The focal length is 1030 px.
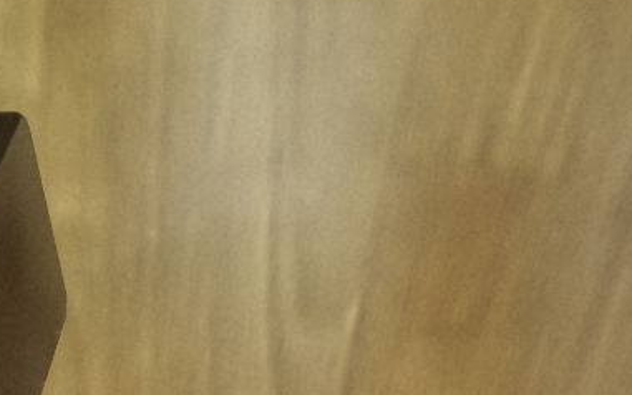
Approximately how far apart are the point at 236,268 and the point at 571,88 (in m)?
0.063

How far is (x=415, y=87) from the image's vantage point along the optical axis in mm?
157

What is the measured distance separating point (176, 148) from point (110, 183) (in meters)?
0.013

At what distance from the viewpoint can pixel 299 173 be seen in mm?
166

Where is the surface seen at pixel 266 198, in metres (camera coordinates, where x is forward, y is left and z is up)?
(0.169, 0.008, 0.000)

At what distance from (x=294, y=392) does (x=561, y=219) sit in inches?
2.30

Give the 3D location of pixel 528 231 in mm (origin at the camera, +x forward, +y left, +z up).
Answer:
(171, -35, -6)

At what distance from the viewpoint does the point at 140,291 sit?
18.0 cm

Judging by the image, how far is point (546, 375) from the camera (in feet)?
0.613

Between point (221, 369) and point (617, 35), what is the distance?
0.090m

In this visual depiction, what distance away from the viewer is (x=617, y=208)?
168 millimetres

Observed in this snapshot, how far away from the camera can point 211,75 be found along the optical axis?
0.158 metres

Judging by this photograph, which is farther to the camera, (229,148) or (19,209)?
(229,148)

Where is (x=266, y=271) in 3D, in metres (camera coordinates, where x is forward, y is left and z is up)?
(0.177, 0.008, -0.012)

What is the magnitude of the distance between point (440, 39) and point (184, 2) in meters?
0.038

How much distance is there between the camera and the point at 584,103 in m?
0.158

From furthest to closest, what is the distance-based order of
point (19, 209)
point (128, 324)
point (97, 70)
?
point (128, 324) > point (97, 70) > point (19, 209)

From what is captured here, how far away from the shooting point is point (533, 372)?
18.7cm

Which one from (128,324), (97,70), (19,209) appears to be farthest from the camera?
(128,324)

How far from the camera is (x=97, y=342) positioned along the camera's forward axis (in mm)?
186

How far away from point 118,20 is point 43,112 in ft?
0.066
